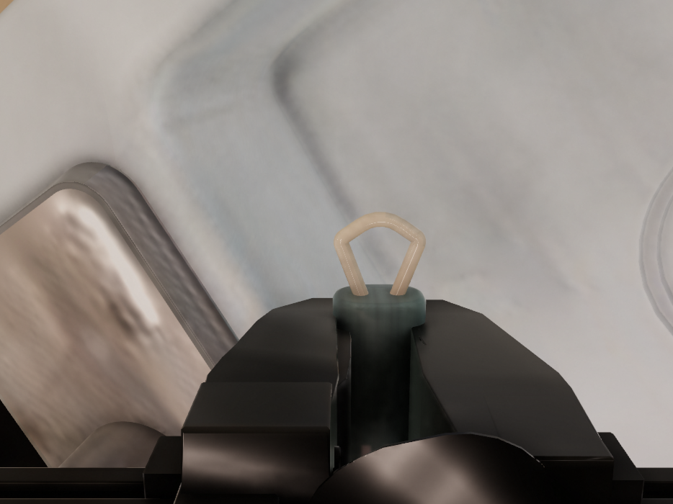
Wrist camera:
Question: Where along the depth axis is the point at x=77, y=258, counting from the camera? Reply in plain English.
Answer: The estimated depth of the point at x=77, y=258 from the camera is 150 mm.

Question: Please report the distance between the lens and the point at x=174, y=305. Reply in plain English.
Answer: The camera is separated from the point at x=174, y=305 by 146 mm.

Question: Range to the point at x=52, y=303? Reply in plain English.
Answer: Looking through the camera, the point at x=52, y=303 is about 156 mm away.

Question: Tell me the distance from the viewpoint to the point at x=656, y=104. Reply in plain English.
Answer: The distance from the camera to the point at x=656, y=104 is 170 mm.

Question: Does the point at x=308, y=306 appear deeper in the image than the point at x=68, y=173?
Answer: No.

